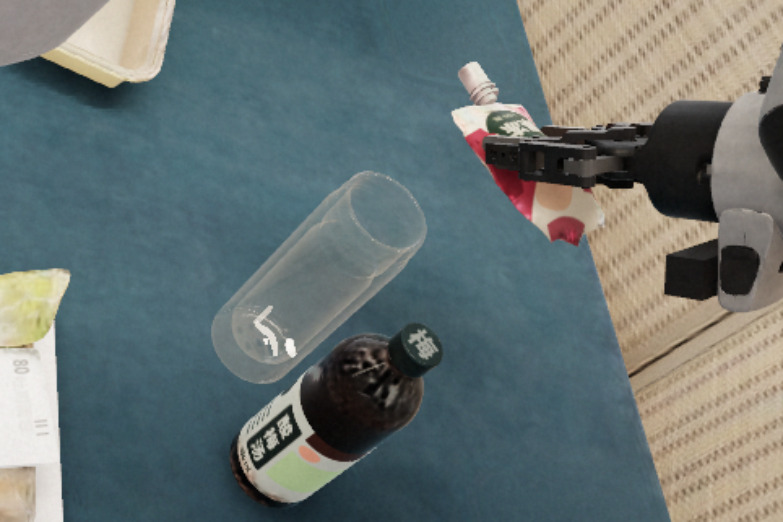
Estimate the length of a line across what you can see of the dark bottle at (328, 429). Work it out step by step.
Physical size ≈ 6.4 cm
Edges: (292, 382), (353, 463)
Size in pixels = sqrt((353 - 292)^2 + (463 - 382)^2) = 101 px
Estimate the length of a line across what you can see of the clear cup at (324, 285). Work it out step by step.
Physical size ≈ 6.6 cm
Edges: (282, 243), (352, 313)
Size in pixels = sqrt((352 - 282)^2 + (313 - 243)^2) = 99 px
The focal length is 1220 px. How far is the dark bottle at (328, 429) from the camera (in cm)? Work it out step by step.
Distance from the camera = focal length * physical size / size in pixels = 1220 * 6.4 / 101 = 77.3 cm
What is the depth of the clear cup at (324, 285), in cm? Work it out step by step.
Distance from the camera = focal length * physical size / size in pixels = 1220 * 6.6 / 99 = 81.3 cm
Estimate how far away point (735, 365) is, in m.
1.254
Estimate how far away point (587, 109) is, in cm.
141.7
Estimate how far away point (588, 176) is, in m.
0.754
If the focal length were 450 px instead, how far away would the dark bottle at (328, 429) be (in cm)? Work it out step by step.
Distance from the camera = focal length * physical size / size in pixels = 450 * 6.4 / 101 = 28.5 cm
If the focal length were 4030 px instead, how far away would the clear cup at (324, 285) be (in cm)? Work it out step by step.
Distance from the camera = focal length * physical size / size in pixels = 4030 * 6.6 / 99 = 268.7 cm
